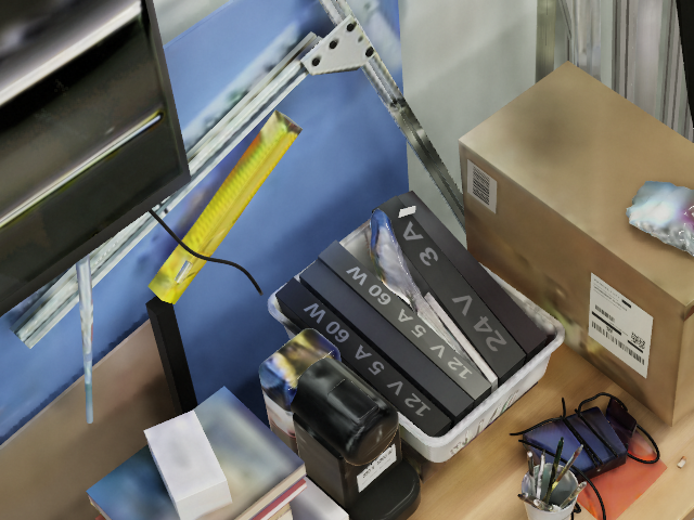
Query: distance camera the black carton near (534, 334)
Use feet. A rough figure will do. Return JSON.
Result: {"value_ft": 7}
Query: In this picture, how far from the camera is the small white box near (197, 480) in feet? A rough figure will do. Return JSON.
Result: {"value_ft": 6}
Query: Guess how far the white plastic bin near (439, 444) is from the lens. Use feet. A rough figure will do. Return JSON.
Result: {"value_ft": 7}
Query: Is it the case that pixel (121, 454) is closer to the camera than pixel (528, 50)? Return JSON.
Result: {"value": true}
Query: The white plastic bin near (439, 444) to pixel (386, 267), how far in feet? A rough figure will do. Return JSON.
Result: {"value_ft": 1}
Query: Compare the depth of pixel (222, 55) and pixel (239, 388). Which is farther? Return JSON.
Result: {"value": "pixel (239, 388)"}
Query: What distance separates pixel (64, 390) from the camera in feet? A rough figure will do. Return JSON.
Result: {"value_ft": 7}
